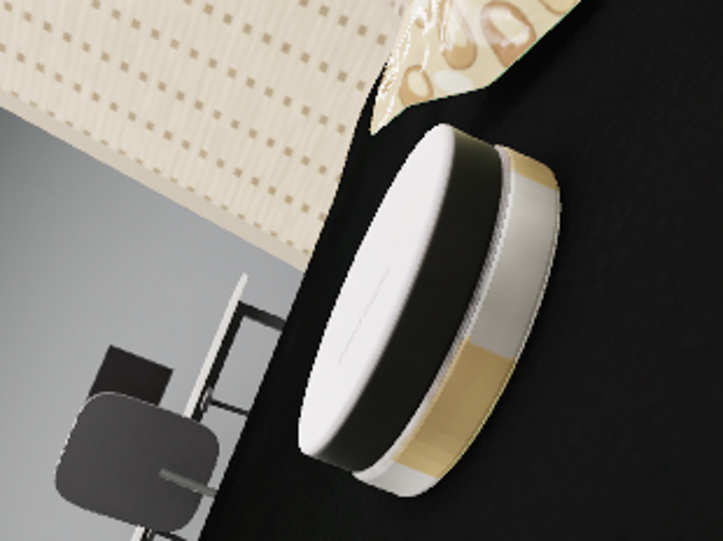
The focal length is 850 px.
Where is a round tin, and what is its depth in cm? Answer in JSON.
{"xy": [488, 364], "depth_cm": 14.5}
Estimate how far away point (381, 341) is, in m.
0.144
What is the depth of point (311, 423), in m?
0.177
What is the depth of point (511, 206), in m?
0.150
